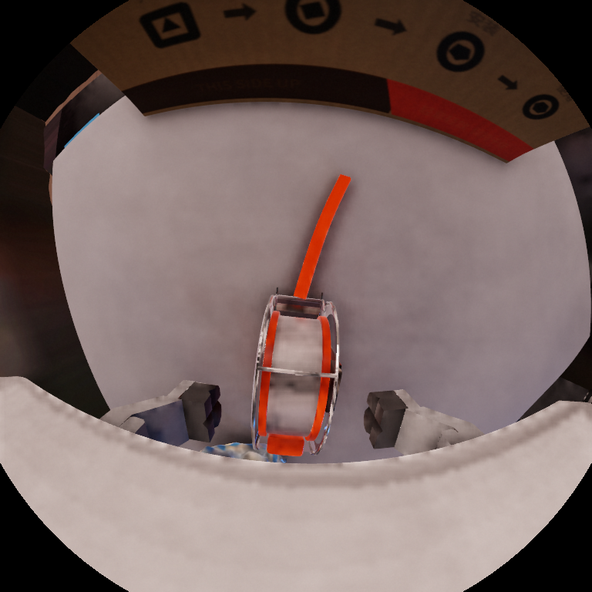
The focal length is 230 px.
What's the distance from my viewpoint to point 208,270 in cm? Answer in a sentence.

Seen from the camera, point 208,270 lies at a depth of 11.8 centimetres.

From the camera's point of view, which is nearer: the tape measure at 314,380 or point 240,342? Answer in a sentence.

The nearer to the camera, of the tape measure at 314,380 and point 240,342, is the tape measure at 314,380.

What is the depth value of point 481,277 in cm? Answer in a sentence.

Point 481,277 lies at roughly 12.0 centimetres from the camera.

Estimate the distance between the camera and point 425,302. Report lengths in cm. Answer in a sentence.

The camera's distance to point 425,302 comes out to 12.1 centimetres.

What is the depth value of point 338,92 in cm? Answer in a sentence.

Point 338,92 lies at roughly 9.5 centimetres from the camera.

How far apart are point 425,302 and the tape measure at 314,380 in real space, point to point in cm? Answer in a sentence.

The Euclidean distance from point 425,302 to the tape measure at 314,380 measures 8.8 centimetres.

